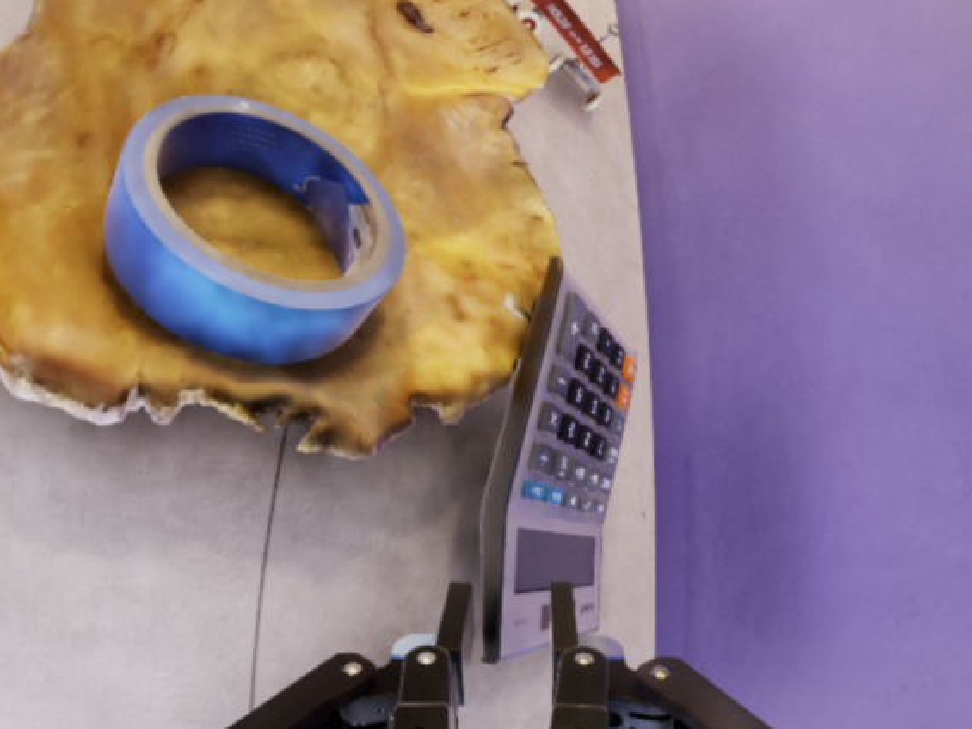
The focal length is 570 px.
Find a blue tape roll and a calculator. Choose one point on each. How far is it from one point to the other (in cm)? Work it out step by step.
Blue tape roll: at (288, 308), depth ~ 12.8 cm
Calculator: at (565, 513), depth ~ 22.6 cm
Difference across the image ~ 9.9 cm
Depth difference = 22.6 - 12.8 = 9.8 cm
Straight-line distance = sqrt(difference across the image**2 + depth difference**2) = sqrt(9.9**2 + 9.8**2) = 13.9 cm
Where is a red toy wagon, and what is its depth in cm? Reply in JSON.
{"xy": [530, 11], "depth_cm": 32.3}
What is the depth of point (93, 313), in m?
0.113
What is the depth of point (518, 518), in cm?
19.0
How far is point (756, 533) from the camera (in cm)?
31.1
